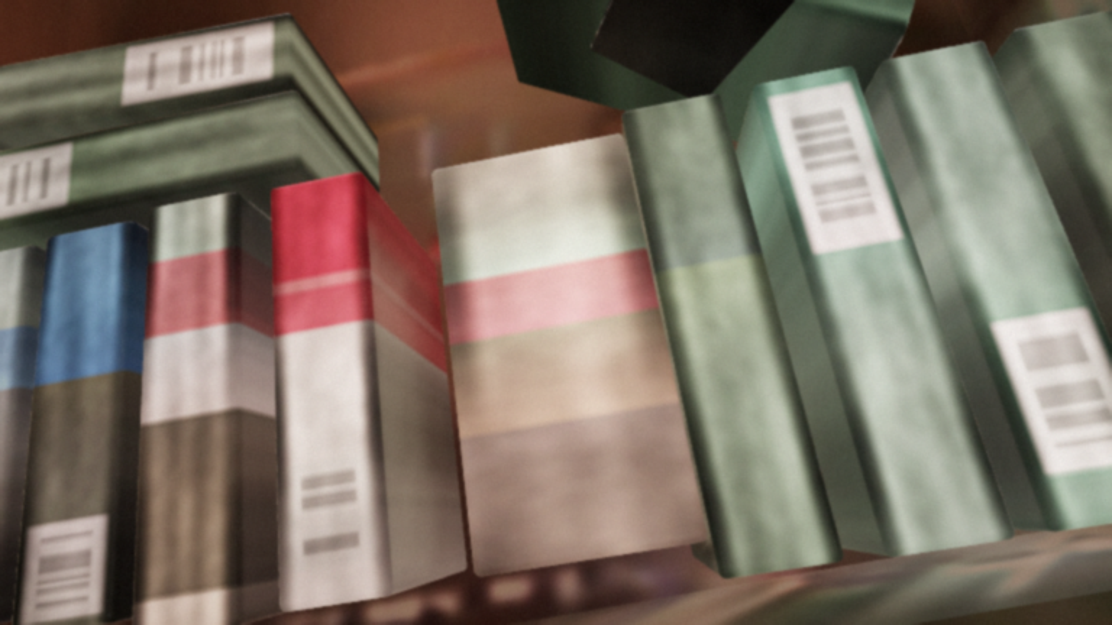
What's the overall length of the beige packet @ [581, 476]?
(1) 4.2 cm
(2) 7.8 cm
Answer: 2
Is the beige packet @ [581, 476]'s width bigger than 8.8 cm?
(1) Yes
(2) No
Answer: 2
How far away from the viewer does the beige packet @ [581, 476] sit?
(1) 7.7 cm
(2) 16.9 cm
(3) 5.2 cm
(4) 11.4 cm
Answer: 4
